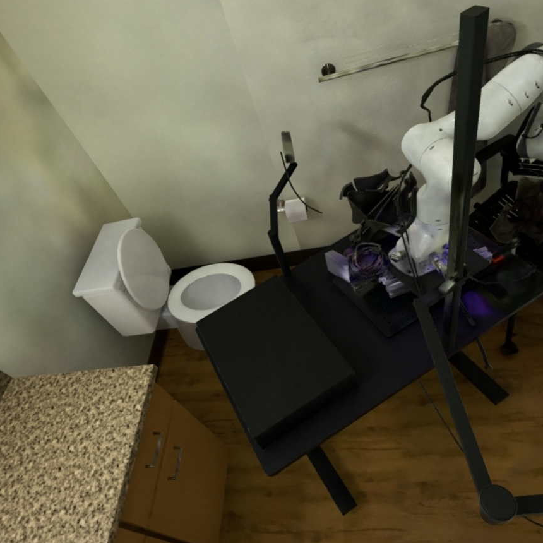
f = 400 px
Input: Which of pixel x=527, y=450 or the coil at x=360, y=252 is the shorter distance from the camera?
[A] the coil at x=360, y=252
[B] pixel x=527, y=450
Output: A
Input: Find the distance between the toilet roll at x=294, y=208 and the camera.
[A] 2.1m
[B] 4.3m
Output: A
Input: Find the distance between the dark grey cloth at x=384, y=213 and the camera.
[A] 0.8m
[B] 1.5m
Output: B
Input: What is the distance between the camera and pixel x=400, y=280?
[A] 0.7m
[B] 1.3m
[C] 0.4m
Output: B
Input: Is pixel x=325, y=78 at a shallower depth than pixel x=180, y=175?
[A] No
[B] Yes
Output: B
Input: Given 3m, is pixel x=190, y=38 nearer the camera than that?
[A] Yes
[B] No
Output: A
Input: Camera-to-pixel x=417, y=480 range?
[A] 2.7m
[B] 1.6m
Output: B
